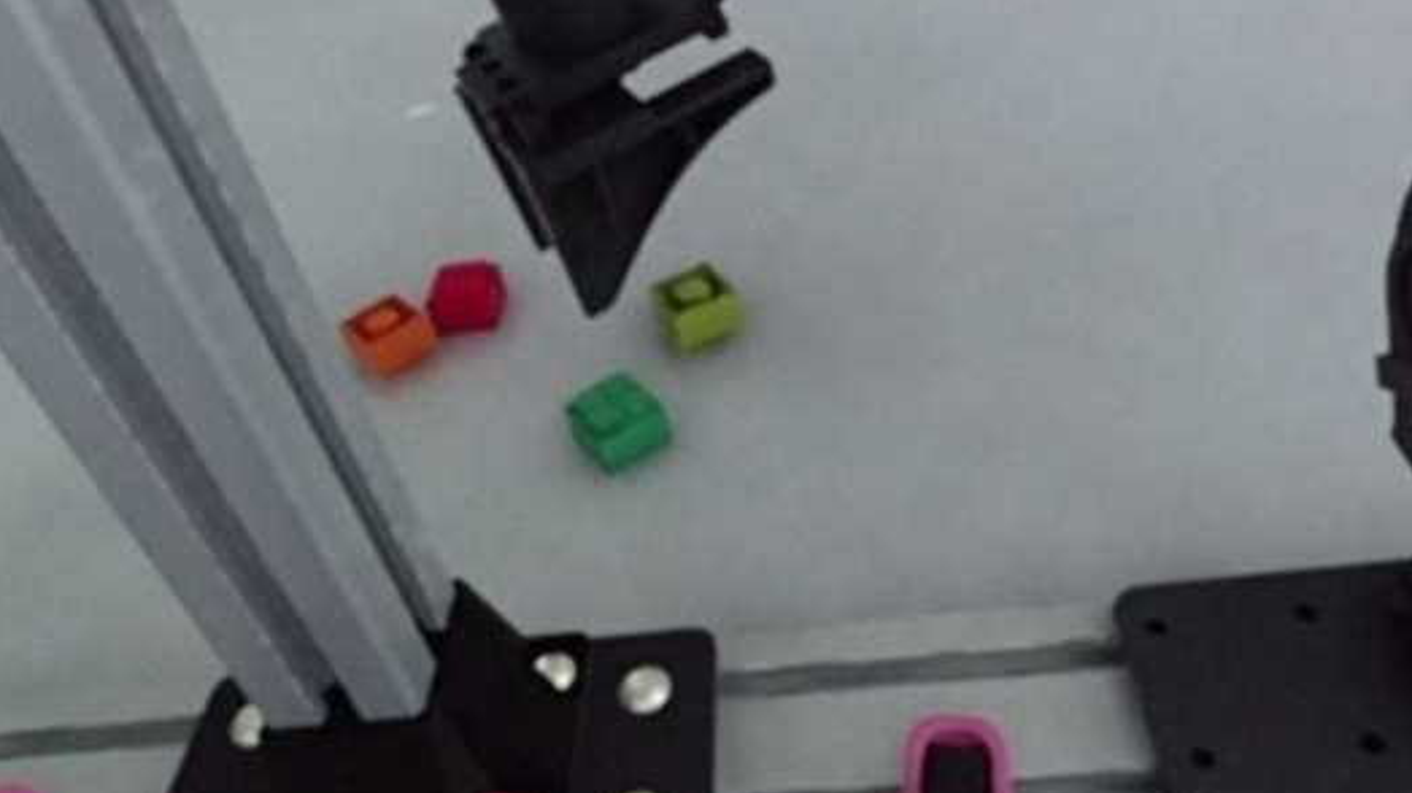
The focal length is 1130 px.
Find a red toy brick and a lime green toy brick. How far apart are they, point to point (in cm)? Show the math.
Red toy brick: pixel (473, 287), depth ≈ 55.0 cm
Lime green toy brick: pixel (714, 314), depth ≈ 51.1 cm
Difference across the image ≈ 11.8 cm
Depth difference = 55.0 − 51.1 = 3.9 cm
Straight-line distance = √(difference across the image² + depth difference²) = √(11.8² + 3.9²) = 12.4 cm
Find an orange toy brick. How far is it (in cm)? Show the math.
Pixel: (392, 325)
Edge pixels: (355, 355), (426, 315)
Apparent size = √((426 − 355)² + (355 − 315)²) = 81 px
Physical size ≈ 3.9 cm
Depth = focal length × physical size / apparent size = 1130 × 3.9 / 81 = 54.4 cm
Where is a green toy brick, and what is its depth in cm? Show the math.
Pixel: (614, 424)
Edge pixels: (595, 383), (639, 458)
Apparent size = √((639 − 595)² + (458 − 383)²) = 87 px
Physical size ≈ 3.7 cm
Depth = focal length × physical size / apparent size = 1130 × 3.7 / 87 = 48.1 cm
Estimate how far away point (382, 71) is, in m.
0.859
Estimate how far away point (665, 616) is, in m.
0.403
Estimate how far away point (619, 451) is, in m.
0.460
